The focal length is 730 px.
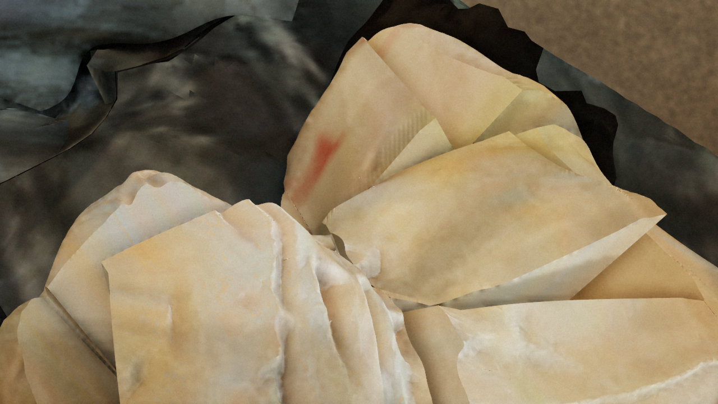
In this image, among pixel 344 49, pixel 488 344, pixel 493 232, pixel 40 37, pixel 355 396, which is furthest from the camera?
pixel 344 49

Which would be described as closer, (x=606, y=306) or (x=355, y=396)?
(x=355, y=396)

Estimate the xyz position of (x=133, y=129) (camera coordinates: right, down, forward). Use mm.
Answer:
(-99, -32, 320)

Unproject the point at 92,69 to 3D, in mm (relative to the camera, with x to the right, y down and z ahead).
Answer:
(-96, -48, 262)

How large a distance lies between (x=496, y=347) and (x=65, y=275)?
0.377ft

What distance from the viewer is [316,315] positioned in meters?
0.161

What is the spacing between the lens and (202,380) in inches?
5.69

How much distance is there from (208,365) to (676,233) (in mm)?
380

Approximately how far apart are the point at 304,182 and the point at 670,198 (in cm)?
28.3

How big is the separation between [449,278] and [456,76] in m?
0.099

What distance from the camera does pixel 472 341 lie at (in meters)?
0.192

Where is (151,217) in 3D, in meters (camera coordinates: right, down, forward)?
(-0.054, 0.004, 0.192)

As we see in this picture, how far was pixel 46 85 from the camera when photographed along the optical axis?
0.264m

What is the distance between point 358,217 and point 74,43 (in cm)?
12.4

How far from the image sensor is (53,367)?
17.7cm

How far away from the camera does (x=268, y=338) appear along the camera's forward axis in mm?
151

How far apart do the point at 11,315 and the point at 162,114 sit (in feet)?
0.552

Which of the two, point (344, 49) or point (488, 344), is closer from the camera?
point (488, 344)

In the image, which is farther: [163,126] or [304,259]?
[163,126]

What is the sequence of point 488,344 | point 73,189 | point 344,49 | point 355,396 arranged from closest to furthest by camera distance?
point 355,396 → point 488,344 → point 73,189 → point 344,49

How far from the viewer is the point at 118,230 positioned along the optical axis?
0.191 m

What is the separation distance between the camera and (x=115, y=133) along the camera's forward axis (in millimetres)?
319

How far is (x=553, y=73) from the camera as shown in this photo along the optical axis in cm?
49.9
